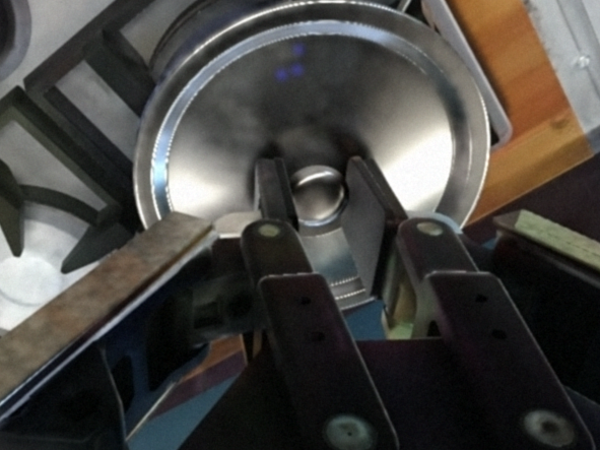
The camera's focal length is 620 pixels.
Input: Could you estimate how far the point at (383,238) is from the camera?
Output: 14 centimetres
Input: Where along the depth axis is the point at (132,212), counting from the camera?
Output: 27 centimetres
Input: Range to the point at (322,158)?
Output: 17 centimetres
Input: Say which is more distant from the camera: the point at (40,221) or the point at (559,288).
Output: the point at (40,221)
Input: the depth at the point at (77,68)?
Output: 23 centimetres
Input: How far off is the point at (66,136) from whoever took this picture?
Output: 25 centimetres
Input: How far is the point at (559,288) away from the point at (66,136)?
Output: 19 centimetres
